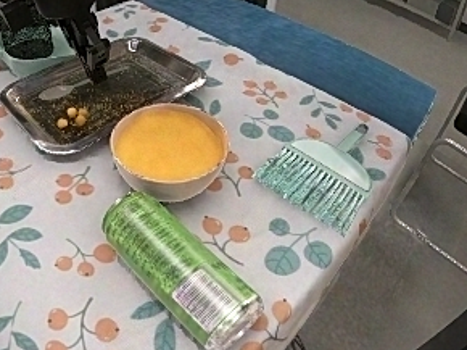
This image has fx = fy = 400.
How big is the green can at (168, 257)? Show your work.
Physical span ≈ 15.2 cm
Opposite edges: (114, 203), (244, 333)
Span in the image = √((244 − 114)² + (333 − 203)²) = 184 px
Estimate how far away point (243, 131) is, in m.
0.49
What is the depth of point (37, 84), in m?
0.54
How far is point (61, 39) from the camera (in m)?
0.65
